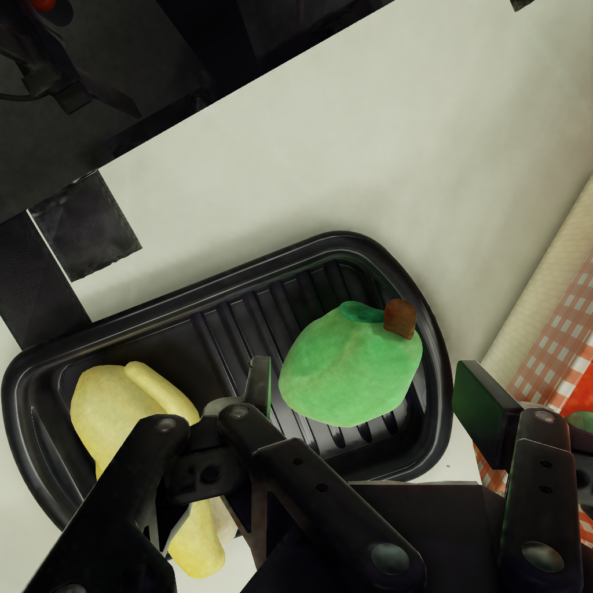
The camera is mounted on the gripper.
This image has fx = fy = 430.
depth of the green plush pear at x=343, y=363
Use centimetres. That's 18.9 cm.
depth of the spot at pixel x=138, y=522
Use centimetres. That's 8.4 cm.
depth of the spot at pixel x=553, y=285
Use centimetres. That's 21.6 cm.
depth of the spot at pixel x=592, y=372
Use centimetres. That's 23.0 cm.
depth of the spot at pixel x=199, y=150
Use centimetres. That's 24.7 cm.
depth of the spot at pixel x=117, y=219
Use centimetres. That's 25.5 cm.
